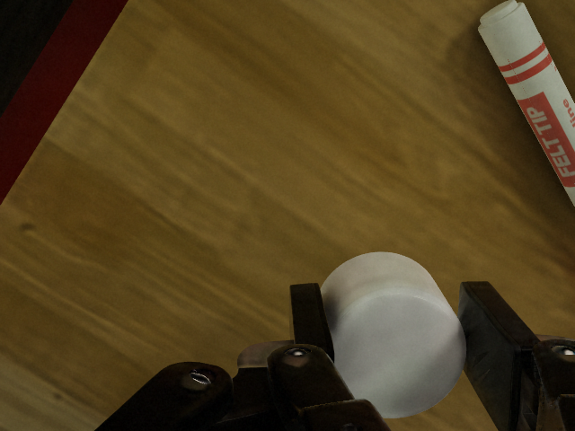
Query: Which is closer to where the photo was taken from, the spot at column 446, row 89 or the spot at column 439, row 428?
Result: the spot at column 446, row 89
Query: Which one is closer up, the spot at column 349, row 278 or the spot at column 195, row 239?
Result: the spot at column 349, row 278
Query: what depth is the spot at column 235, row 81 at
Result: 215 mm
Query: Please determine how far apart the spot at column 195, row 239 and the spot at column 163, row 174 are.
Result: 25 mm
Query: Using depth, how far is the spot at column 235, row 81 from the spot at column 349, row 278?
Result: 86 mm
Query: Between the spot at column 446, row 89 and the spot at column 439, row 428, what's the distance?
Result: 129 mm
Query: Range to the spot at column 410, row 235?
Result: 231 mm
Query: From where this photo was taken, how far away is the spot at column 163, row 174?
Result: 224 mm
